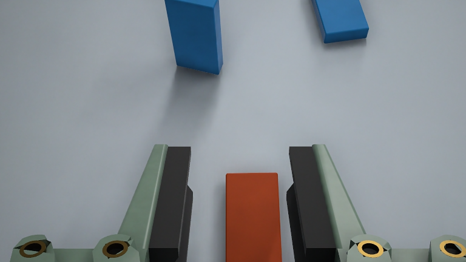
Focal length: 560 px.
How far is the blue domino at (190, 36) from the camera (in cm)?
24.6
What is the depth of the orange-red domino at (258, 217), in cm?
20.7
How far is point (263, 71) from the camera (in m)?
0.254
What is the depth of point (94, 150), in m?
0.236
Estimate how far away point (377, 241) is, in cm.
13.5
